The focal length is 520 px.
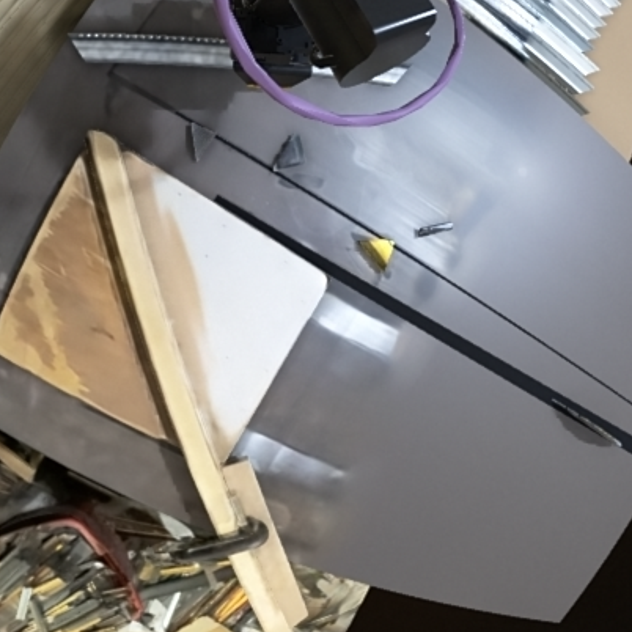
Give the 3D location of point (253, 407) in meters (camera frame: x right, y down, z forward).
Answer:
(-0.059, 0.088, 0.493)

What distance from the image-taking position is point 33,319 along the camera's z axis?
1.427ft

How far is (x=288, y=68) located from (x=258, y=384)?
0.28 meters

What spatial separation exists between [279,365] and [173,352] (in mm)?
100

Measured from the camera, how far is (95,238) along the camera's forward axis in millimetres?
435

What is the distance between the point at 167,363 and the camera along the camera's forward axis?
17.70 inches

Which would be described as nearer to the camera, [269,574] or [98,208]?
[98,208]

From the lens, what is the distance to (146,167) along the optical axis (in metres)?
0.43

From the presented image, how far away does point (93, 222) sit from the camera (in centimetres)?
43.2

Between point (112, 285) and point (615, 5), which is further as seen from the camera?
point (615, 5)

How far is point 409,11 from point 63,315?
38.4 centimetres

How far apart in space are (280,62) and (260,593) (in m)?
0.51

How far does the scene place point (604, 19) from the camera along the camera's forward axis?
560 mm

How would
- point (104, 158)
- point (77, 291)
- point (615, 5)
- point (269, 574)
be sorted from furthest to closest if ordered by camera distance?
point (615, 5) → point (269, 574) → point (77, 291) → point (104, 158)

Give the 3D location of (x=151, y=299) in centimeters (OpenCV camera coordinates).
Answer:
(-14.2, -1.3, 43.7)

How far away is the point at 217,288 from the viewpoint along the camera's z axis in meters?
0.47

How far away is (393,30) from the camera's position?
0.21m
